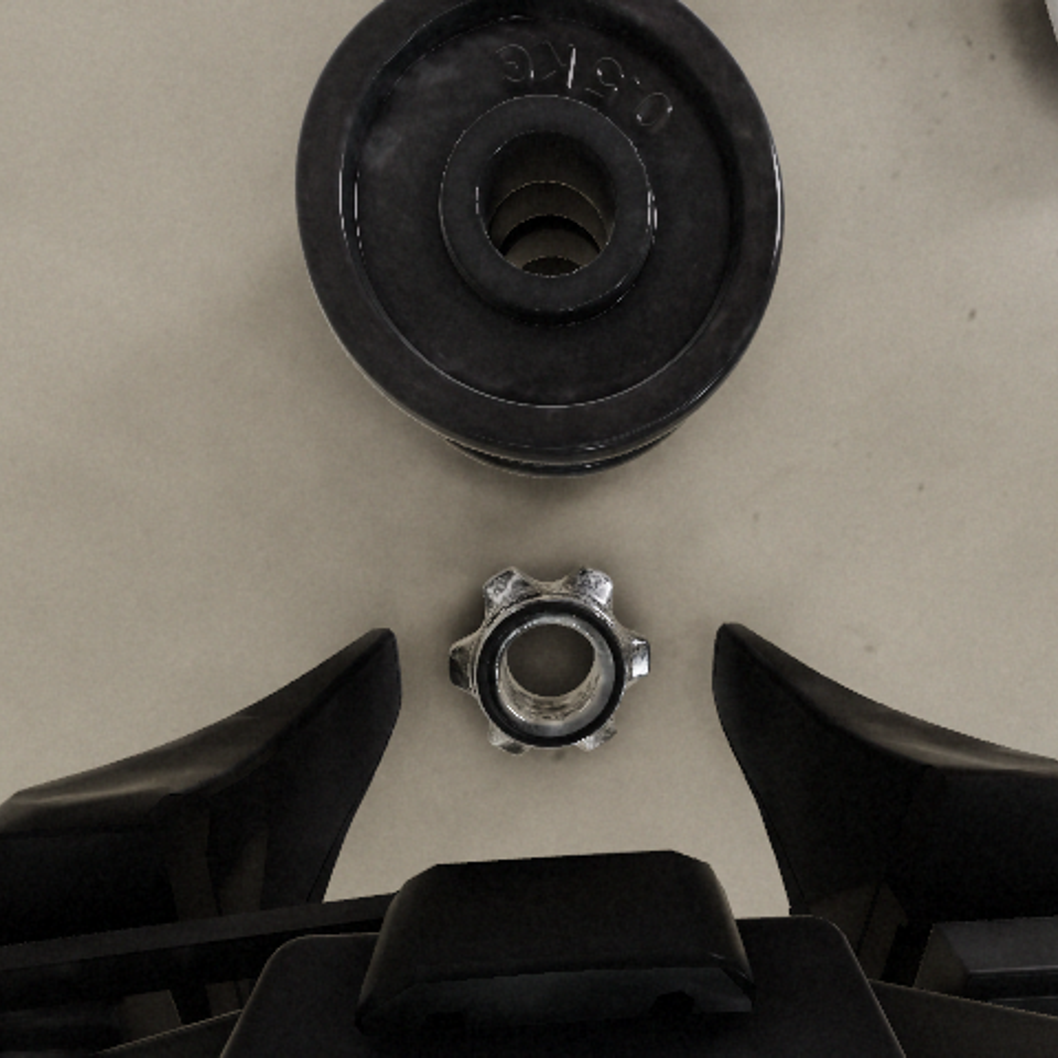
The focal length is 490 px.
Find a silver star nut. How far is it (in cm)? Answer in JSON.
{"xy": [499, 697], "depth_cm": 12.3}
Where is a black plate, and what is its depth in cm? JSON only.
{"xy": [433, 294], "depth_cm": 9.4}
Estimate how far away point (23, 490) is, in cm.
12.9
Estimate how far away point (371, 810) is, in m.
0.140
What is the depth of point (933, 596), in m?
0.148
